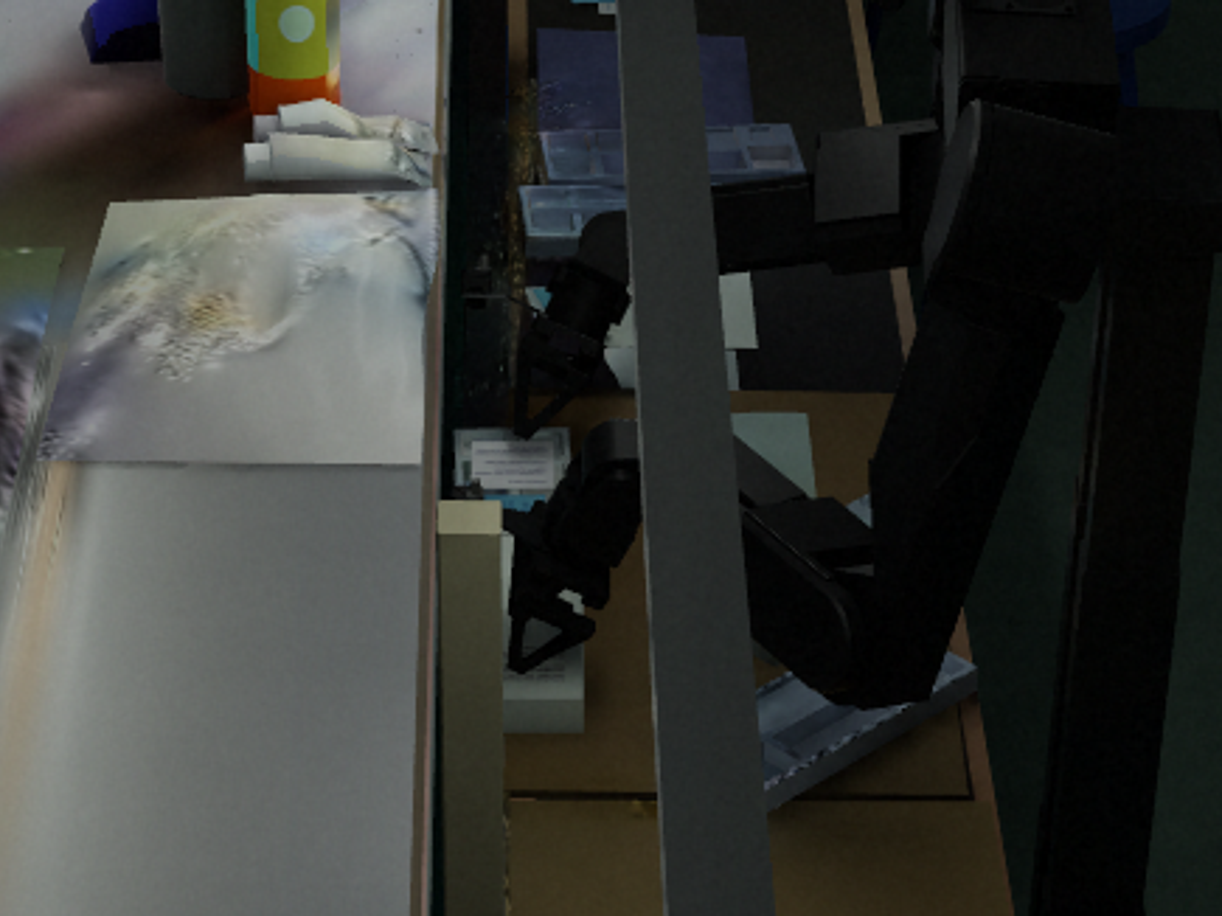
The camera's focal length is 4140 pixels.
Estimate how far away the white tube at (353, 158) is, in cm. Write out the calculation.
Physical span ≈ 13.4 cm
Opposite edges: (244, 157), (423, 159)
Apparent span = √((423 - 244)² + (159 - 157)²) = 179 px
Depth = focal length · physical span / apparent span = 4140 · 13.4 / 179 = 309.9 cm
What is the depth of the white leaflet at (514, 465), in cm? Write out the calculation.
Physical span ≈ 6.9 cm
Opposite edges: (471, 465), (553, 465)
Apparent span = 553 - 471 = 82 px
Depth = focal length · physical span / apparent span = 4140 · 6.9 / 82 = 348.4 cm
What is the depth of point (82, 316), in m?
2.771
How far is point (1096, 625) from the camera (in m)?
3.190
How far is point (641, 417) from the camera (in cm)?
200.8
